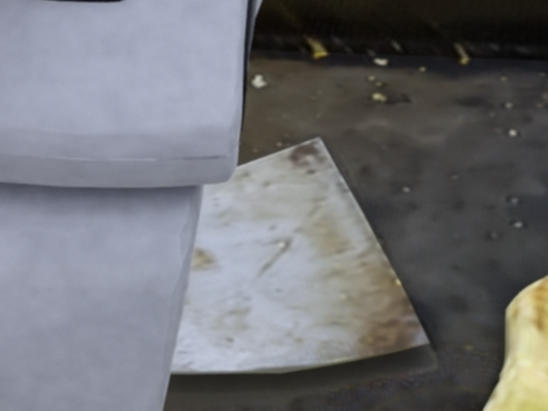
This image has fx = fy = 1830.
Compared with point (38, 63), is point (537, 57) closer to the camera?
No.
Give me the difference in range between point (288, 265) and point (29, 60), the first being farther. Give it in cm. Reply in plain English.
Roughly 26.7 cm farther from the camera.
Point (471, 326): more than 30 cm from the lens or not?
Yes.
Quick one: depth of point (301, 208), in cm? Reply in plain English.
The depth is 61.4 cm.
